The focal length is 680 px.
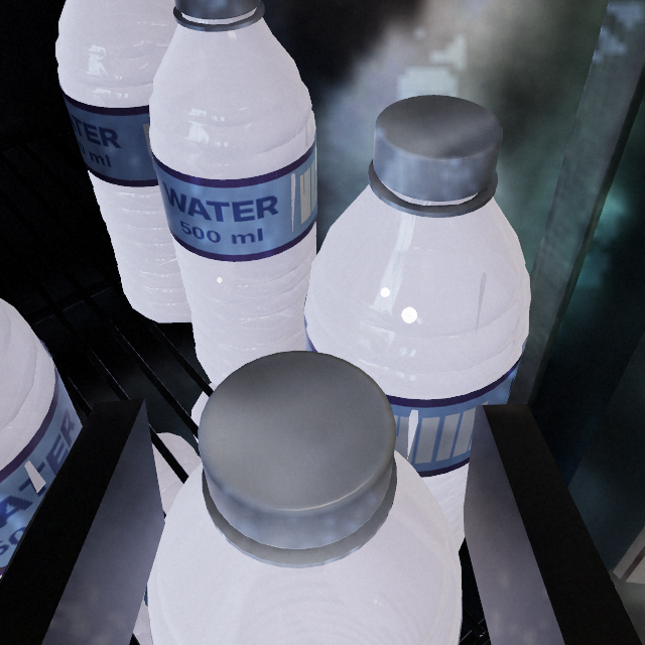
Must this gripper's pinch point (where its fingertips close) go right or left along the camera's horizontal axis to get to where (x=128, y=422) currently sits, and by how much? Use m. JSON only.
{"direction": "left", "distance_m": 0.021}

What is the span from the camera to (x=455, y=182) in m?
0.145

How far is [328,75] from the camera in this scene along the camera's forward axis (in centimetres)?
28.0

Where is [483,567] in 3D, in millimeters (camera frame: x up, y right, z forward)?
(-30, 19, 82)

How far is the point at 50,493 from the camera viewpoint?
0.070 metres

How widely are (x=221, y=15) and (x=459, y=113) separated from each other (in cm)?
9.9

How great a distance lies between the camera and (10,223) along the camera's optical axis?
1.829 feet

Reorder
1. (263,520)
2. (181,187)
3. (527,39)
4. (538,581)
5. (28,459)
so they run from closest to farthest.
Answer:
1. (538,581)
2. (263,520)
3. (28,459)
4. (527,39)
5. (181,187)

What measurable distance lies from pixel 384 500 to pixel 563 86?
146mm

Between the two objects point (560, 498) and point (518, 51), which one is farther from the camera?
point (518, 51)

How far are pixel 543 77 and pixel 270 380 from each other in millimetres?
146

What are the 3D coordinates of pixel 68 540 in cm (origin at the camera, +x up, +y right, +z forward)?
(-2.1, -2.4, 6.5)

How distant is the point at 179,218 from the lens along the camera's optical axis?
0.258 m

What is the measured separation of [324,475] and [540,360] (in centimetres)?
17.9

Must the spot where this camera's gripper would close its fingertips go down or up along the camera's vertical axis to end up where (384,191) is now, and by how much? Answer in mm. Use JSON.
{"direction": "up", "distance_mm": 48}

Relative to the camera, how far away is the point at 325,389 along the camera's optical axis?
0.100 m

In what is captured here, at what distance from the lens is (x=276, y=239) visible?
0.857 ft

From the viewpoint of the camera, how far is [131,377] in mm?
486

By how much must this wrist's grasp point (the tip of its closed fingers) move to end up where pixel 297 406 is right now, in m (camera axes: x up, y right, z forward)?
(0.006, -0.002, 0.005)

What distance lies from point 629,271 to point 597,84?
0.193 feet

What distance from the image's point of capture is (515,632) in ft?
0.224

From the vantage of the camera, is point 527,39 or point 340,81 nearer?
point 527,39

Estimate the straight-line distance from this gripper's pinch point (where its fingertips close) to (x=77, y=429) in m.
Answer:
0.119

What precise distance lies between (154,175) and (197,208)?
0.058 meters

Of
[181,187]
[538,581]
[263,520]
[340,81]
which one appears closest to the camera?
[538,581]

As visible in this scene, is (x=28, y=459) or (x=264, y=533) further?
(x=28, y=459)

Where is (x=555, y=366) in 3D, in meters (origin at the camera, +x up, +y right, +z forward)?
(-0.016, 0.087, 0.254)
